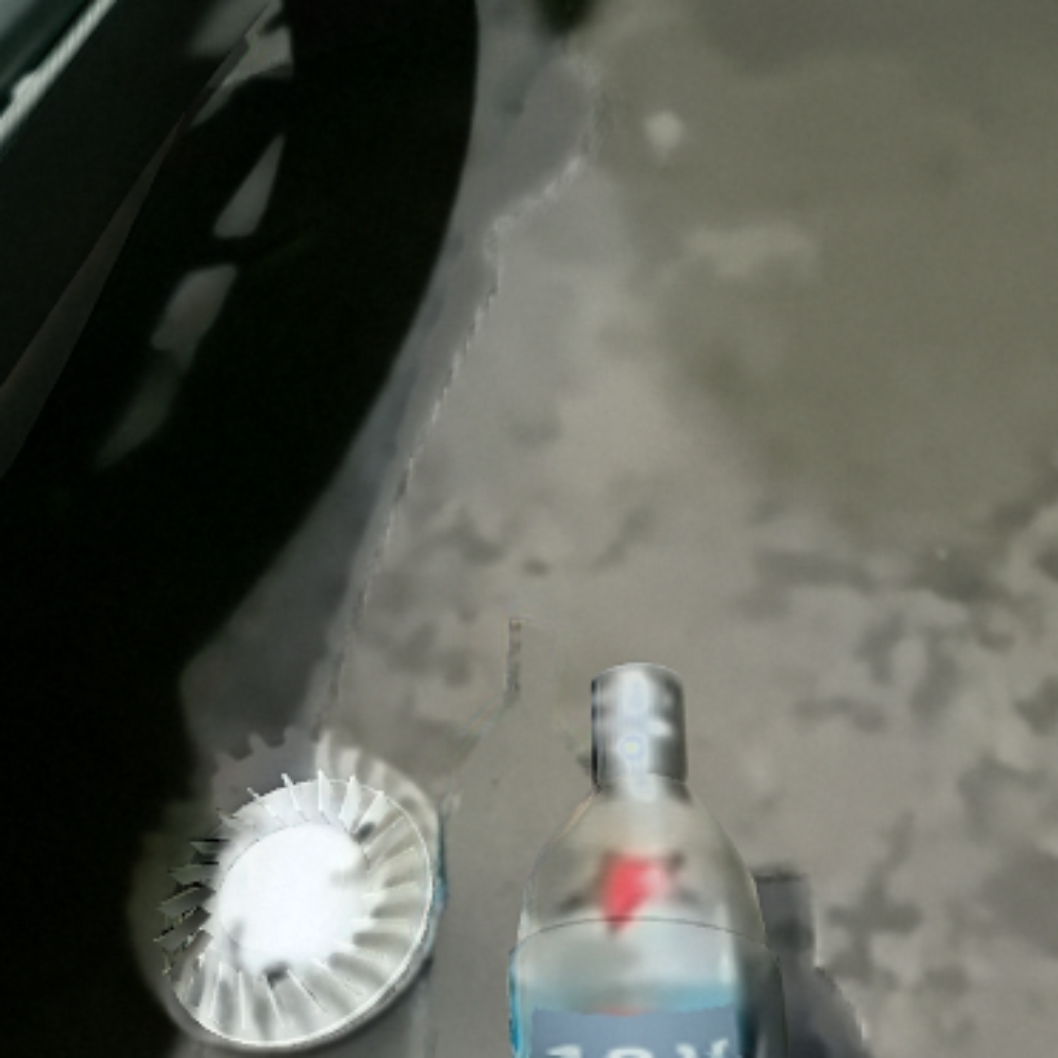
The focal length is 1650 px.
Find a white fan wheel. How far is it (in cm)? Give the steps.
Pixel: (288, 908)
Edge pixels: (189, 1012), (396, 805)
Size in the image = √((396 - 189)² + (1012 - 805)²) = 293 px
Actual size ≈ 11.5 cm
Distance from the camera = focal length · actual size / size in the image = 1650 · 11.5 / 293 = 64.8 cm
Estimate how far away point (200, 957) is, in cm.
66.7
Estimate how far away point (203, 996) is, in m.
0.66
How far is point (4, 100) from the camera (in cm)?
47.4
